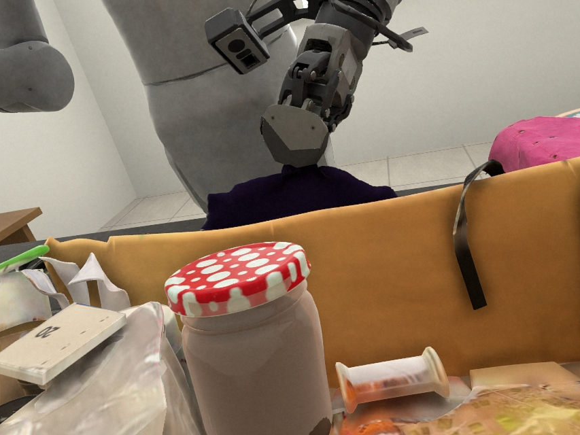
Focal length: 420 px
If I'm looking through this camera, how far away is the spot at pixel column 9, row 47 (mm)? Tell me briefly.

Maybe 561 mm.

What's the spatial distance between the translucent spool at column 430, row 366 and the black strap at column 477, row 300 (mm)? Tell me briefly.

It comes to 47 mm.

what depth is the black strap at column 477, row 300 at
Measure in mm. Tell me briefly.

It's 208 mm away.

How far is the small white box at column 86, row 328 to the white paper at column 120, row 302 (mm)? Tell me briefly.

It's about 71 mm.

